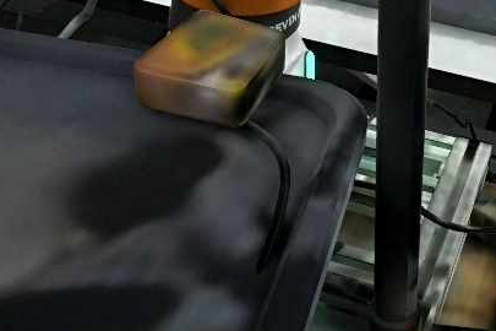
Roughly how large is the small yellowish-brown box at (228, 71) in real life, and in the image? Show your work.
Actual size ~ 9.0 cm
Endpoints: (148, 51), (275, 83)
Size in pixels = sqrt((275 - 148)**2 + (83 - 51)**2) = 131 px
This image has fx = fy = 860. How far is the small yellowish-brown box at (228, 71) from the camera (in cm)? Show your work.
Distance from the camera = focal length * actual size / size in pixels = 860 * 9.0 / 131 = 59.1 cm
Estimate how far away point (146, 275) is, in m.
0.464
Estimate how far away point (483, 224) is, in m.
0.814
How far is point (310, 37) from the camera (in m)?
1.037
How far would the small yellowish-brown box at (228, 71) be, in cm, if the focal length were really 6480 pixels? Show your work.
Distance from the camera = focal length * actual size / size in pixels = 6480 * 9.0 / 131 = 445.2 cm
